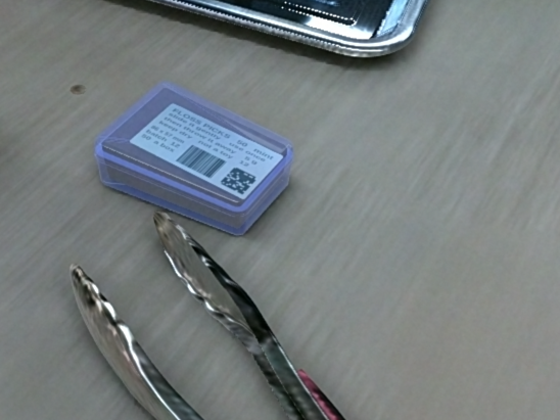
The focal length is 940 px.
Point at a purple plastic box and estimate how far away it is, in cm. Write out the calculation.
Position in the image: (178, 168)
Edges: (113, 121), (274, 200)
Apparent size = √((274 - 113)² + (200 - 121)²) = 179 px
Physical size ≈ 8.5 cm
Depth = focal length · physical size / apparent size = 940 · 8.5 / 179 = 44.6 cm
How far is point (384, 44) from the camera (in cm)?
54.9
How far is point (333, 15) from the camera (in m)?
0.586
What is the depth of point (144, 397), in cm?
36.8
